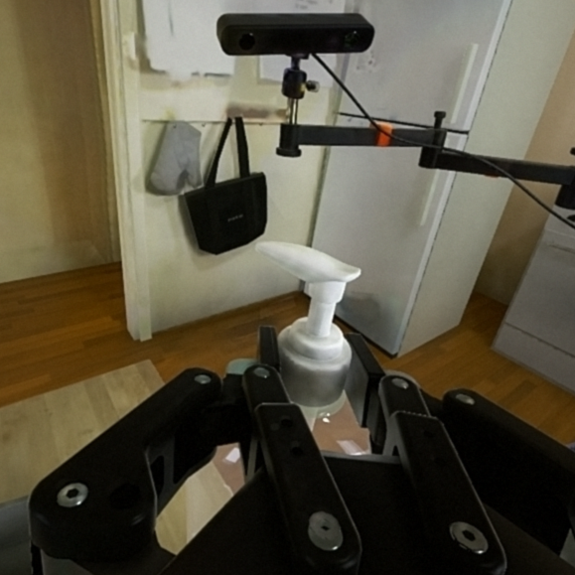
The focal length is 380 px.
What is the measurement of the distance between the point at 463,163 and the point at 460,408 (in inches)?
20.17

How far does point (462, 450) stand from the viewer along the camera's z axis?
0.403ft

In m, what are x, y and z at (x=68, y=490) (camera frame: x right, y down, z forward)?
(-0.043, 0.038, 0.071)

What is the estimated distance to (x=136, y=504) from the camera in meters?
0.071

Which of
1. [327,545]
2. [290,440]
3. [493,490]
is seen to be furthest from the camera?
[493,490]

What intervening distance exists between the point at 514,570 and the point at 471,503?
0.036ft

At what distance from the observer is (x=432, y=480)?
0.276 ft

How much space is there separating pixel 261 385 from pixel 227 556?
0.164ft

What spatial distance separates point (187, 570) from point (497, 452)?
0.315 feet

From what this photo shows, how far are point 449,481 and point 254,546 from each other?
0.042m

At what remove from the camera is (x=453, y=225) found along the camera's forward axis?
1860 millimetres

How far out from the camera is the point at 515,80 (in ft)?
5.347

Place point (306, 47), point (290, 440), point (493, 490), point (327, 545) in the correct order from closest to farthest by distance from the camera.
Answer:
point (327, 545) < point (290, 440) < point (493, 490) < point (306, 47)

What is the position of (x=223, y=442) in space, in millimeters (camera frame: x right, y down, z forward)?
(-21, 46, 117)

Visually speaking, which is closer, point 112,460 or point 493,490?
point 112,460

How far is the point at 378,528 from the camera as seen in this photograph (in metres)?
0.078

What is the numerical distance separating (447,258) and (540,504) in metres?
2.010

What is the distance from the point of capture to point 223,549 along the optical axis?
69 millimetres

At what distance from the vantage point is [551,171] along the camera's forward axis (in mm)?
544

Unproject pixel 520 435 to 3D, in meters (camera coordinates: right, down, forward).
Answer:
(0.060, 0.038, 0.110)

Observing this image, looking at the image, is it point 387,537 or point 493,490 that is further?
point 493,490

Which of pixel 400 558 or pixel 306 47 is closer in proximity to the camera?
pixel 400 558

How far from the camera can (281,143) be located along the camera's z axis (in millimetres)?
450
